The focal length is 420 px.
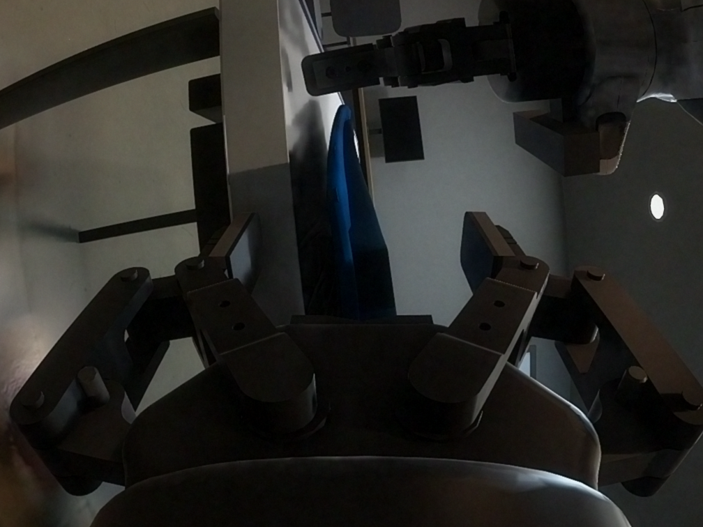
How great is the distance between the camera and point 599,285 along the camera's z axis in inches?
3.81

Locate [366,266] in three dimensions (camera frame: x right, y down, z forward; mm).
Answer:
(5, 1, 135)

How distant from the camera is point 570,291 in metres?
0.10

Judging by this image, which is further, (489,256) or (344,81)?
(344,81)

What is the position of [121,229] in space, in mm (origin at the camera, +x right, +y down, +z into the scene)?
(-569, -81, 937)

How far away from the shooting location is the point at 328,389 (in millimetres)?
72

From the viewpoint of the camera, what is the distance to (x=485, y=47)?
0.17 m

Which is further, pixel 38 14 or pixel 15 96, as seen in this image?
pixel 38 14

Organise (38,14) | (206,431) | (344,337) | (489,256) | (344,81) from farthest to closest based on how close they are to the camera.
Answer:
(38,14) > (344,81) > (489,256) > (344,337) > (206,431)

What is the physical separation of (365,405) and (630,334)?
0.06m

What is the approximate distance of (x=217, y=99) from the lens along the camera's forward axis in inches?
8.54

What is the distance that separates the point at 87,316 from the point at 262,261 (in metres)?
0.07

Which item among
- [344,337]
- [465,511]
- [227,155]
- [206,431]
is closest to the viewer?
[465,511]

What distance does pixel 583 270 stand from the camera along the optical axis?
0.10 metres

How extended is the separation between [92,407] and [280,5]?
7.61 inches

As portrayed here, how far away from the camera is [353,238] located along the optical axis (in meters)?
0.13

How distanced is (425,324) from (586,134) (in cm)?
19.2

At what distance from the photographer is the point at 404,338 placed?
8.4cm

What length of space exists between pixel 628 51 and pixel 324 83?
176mm

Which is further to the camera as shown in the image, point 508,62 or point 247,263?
point 508,62

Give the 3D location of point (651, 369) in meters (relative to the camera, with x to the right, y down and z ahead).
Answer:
(0.060, 0.022, 0.068)

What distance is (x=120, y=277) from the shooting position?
10.2 cm
